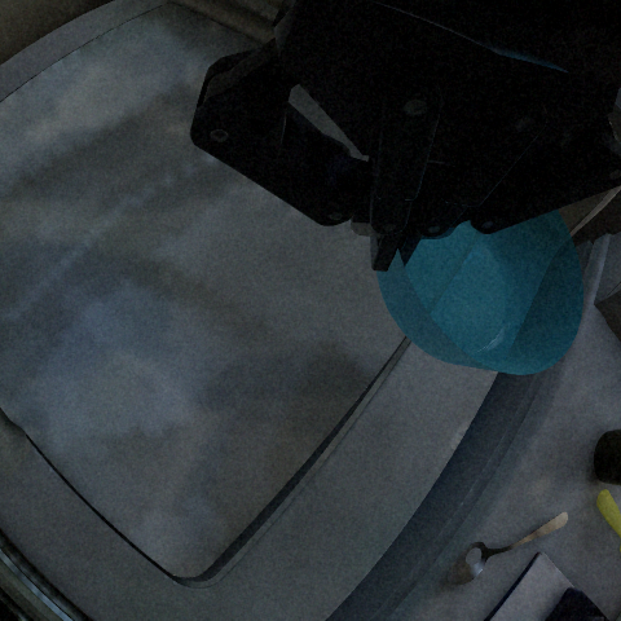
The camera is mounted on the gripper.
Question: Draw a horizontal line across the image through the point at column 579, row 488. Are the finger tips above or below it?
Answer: In the image, the finger tips are above the point at column 579, row 488.

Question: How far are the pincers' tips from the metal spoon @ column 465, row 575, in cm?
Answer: 26.9 centimeters from the fingertips.

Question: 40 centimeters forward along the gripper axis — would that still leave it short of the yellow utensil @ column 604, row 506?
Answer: No

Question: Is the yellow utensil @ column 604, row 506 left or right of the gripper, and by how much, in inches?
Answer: My estimate is 11.1 inches right.

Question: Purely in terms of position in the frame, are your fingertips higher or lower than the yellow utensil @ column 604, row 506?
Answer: The fingertips are higher in the frame.

